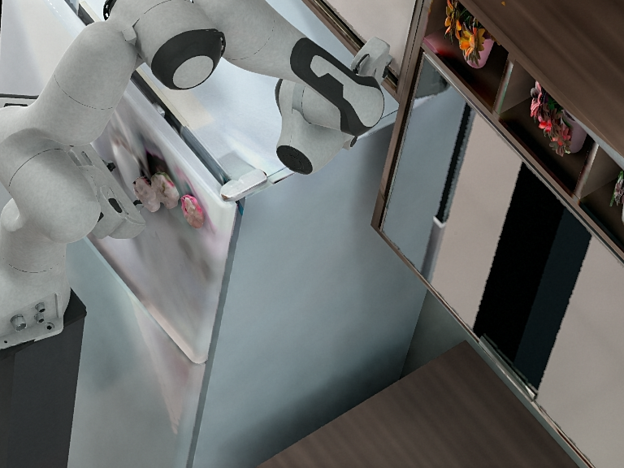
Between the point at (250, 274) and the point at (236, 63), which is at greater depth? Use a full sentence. Of the point at (250, 274) and the point at (236, 63), the camera is farther from the point at (250, 274).
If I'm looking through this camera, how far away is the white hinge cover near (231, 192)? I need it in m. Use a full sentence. The distance from the camera to the white hinge cover near (231, 192) comes out to 4.3 m.
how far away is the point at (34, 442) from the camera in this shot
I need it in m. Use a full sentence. The point at (34, 442) appears at a camera distance of 4.4 m.
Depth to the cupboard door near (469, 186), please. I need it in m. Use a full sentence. The cupboard door near (469, 186) lies at roughly 4.2 m from the camera.
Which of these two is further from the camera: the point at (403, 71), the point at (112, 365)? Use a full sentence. Between the point at (403, 71) and the point at (112, 365), the one lying at greater depth is the point at (112, 365).
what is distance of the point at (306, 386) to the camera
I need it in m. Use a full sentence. The point at (306, 386) lies at roughly 5.2 m from the camera.
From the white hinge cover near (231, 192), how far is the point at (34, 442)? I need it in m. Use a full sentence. The real-world distance between the white hinge cover near (231, 192) and the point at (34, 442) is approximately 0.6 m.
